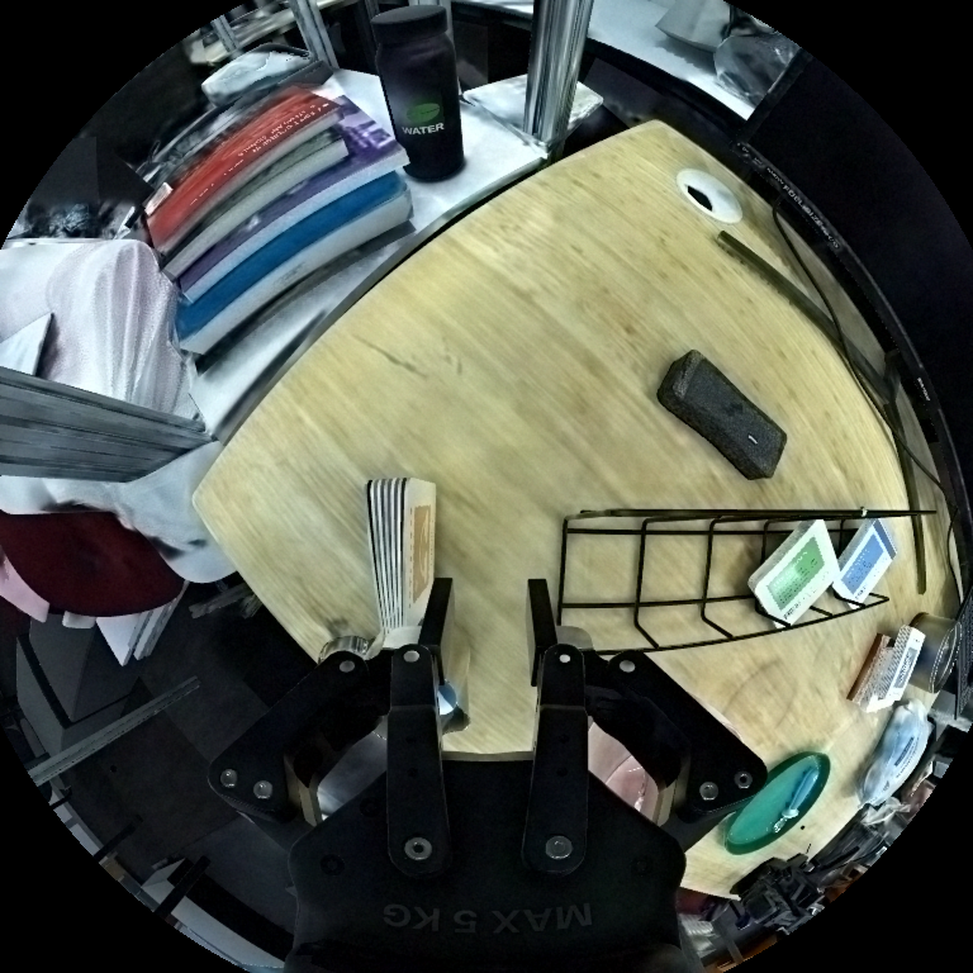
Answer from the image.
Q: Do I correct left or right to get aligned with the black wire rack seen at [715, 513]?
A: right
Q: Report the horizontal and vertical correction that brings the gripper in line with the dark grey eraser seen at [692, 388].
A: 0.161 m right, 0.071 m up
Q: Sideways move to line up with the thick book seen at [286, 271], please.
A: 0.206 m left
